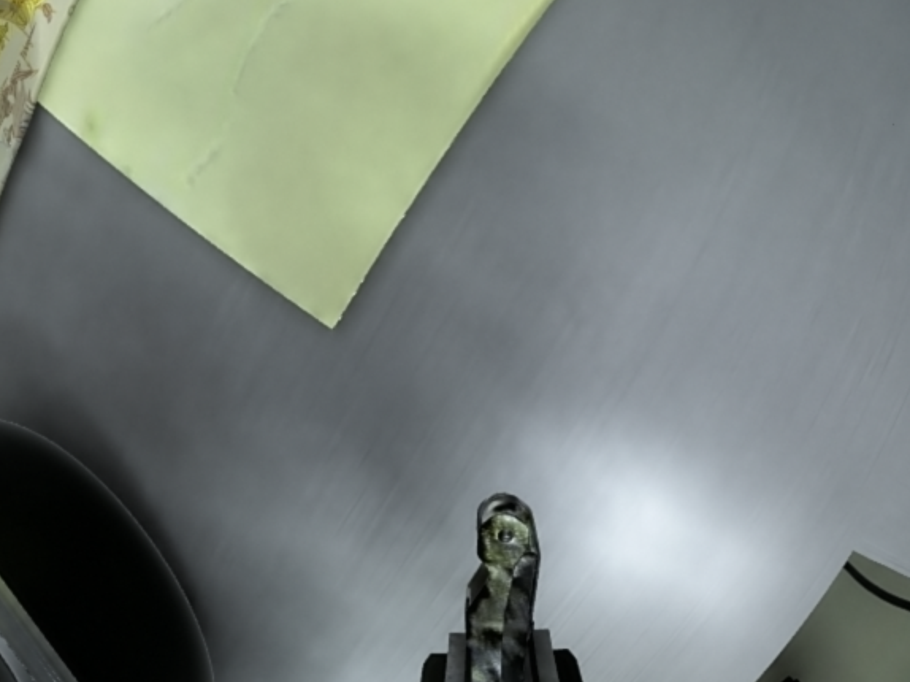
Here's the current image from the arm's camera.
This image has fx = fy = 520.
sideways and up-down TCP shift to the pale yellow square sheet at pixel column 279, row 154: Left by 91 mm, up by 162 mm
